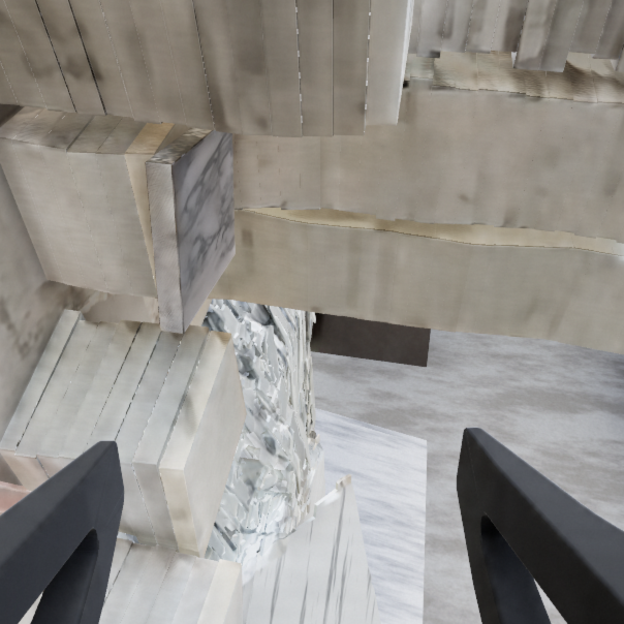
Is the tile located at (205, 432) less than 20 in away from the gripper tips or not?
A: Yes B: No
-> A
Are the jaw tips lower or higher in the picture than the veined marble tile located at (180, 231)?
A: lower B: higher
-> A
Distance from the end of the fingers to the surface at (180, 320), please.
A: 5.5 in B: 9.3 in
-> B
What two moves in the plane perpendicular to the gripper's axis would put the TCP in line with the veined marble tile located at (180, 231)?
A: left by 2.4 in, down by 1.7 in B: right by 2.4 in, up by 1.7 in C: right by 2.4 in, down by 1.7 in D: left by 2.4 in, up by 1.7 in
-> A
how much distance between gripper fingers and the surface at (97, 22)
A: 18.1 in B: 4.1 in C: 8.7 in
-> C
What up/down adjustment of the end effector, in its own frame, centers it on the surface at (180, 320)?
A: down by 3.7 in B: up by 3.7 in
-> A
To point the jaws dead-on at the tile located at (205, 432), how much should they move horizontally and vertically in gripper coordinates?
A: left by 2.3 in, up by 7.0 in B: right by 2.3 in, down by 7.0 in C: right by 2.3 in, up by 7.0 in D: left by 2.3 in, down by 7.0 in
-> D
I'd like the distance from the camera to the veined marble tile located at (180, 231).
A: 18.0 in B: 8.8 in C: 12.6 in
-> C
